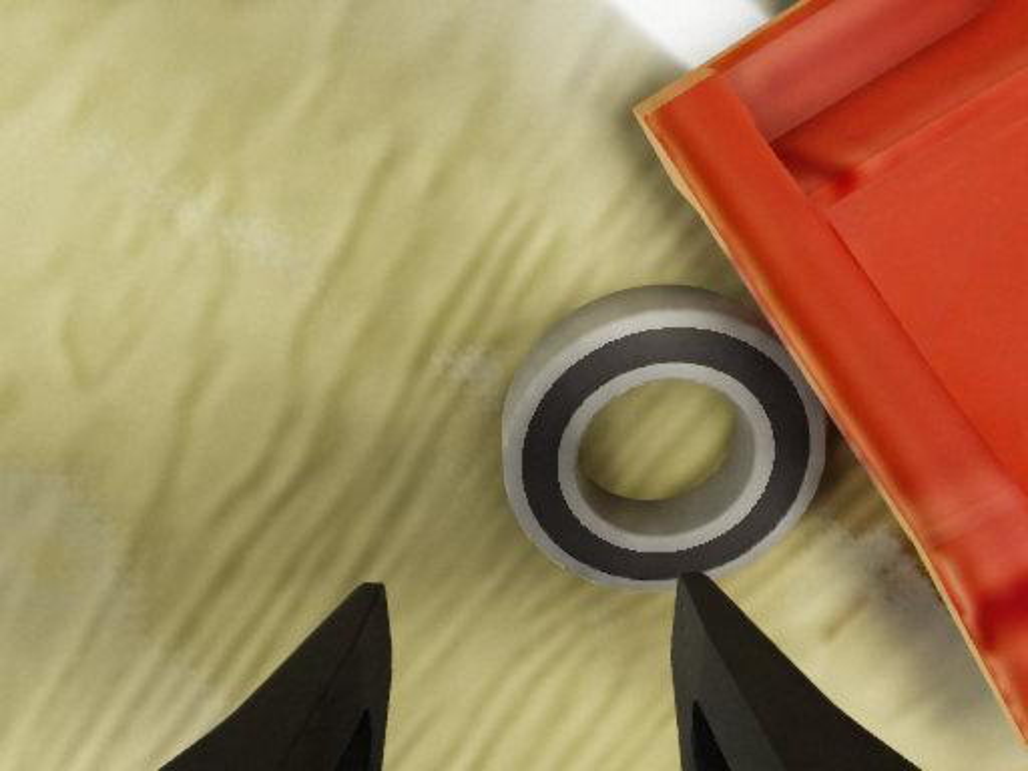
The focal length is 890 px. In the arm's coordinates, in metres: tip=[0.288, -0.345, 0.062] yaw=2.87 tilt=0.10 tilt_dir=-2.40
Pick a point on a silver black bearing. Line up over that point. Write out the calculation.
Silver black bearing: pixel (605, 352)
Where the gripper would land: (518, 455)
Offset right in the image ≈ 0.015 m
Offset up in the image ≈ 0.019 m
Image right, in the arm's axes = (cos(yaw), sin(yaw)) = (cos(2.87), sin(2.87)) = (-0.963, 0.268)
Image up, in the arm's axes = (-sin(yaw), cos(yaw)) = (-0.268, -0.963)
Move = offset right · image right + offset up · image up = 0.015 · (-0.963, 0.268) + 0.019 · (-0.268, -0.963) = (-0.020, -0.014) m
Goal = tip + move = (0.288, -0.345) + (-0.020, -0.014) = (0.268, -0.359) m
Length of the move = √((-0.020)² + (-0.014)²) = 0.024 m
Already lined up (within 0.02 m)? 0.024 ≥ 0.02, so no
